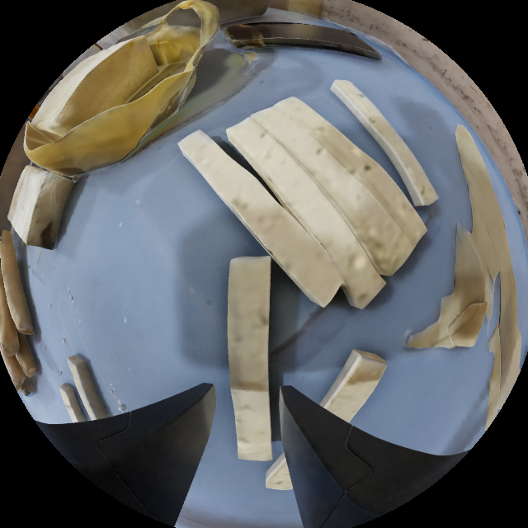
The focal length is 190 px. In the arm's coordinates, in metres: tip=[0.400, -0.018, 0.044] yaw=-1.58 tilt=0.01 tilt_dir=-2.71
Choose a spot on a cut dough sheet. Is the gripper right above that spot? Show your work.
Cut dough sheet: pixel (460, 326)
Spot straight below the gripper: (248, 387)
Error right in the image ≈ 0.134 m
Error up in the image ≈ 0.011 m
Image right, in the arm's axes = (cos(yaw), sin(yaw)) = (cos(-1.58), sin(-1.58)) = (-0.009, -1.000)
Image up, in the arm's axes = (-sin(yaw), cos(yaw)) = (1.000, -0.009)
Move = error right × image right + error up × image up = 0.134 × (-0.009, -1.000) + 0.011 × (1.000, -0.009) = (0.010, -0.134) m
Target = tip + move = (0.400, -0.018) + (0.010, -0.134) = (0.410, -0.152) m
Length of the move = √(0.010² + (-0.134)²) = 0.134 m
Lined up (within 0.02 m)? 0.134 ≥ 0.02, so no
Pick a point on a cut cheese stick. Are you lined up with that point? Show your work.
Cut cheese stick: pixel (256, 280)
Spot straight below the gripper: (248, 387)
Error right in the image ≈ 0.004 m
Error up in the image ≈ 0.045 m
Image right, in the arm's axes = (cos(yaw), sin(yaw)) = (cos(-1.58), sin(-1.58)) = (-0.009, -1.000)
Image up, in the arm's axes = (-sin(yaw), cos(yaw)) = (1.000, -0.009)
Move = error right × image right + error up × image up = 0.004 × (-0.009, -1.000) + 0.045 × (1.000, -0.009) = (0.045, -0.004) m
Target = tip + move = (0.400, -0.018) + (0.045, -0.004) = (0.445, -0.022) m
Length of the move = √(0.045² + (-0.004)²) = 0.045 m
Lined up (within 0.02 m)? 0.045 ≥ 0.02, so no
